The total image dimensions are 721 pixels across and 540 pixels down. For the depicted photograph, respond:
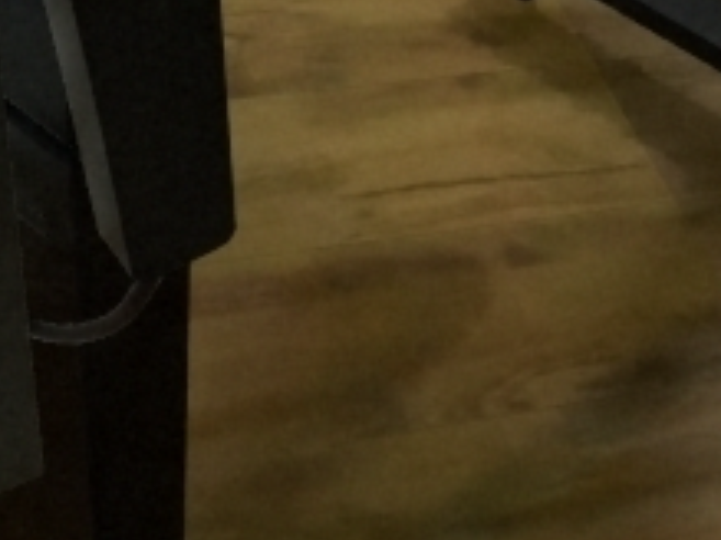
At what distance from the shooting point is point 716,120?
125.4 cm

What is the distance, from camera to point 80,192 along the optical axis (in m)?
0.423

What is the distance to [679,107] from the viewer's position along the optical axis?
126.2 cm

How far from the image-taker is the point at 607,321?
1079 millimetres

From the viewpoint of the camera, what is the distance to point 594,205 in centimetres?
116.4

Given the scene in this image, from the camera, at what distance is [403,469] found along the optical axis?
967mm

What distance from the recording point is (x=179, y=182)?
26.3 centimetres

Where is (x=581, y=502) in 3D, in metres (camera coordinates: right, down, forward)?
(0.148, 0.156, 0.963)

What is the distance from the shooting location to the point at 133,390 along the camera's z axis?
0.515 metres

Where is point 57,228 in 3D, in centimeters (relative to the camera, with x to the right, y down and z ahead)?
(-9.3, -1.2, 44.1)

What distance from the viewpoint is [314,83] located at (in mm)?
1232

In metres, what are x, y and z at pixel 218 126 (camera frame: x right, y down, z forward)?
(-0.025, -0.026, 0.259)
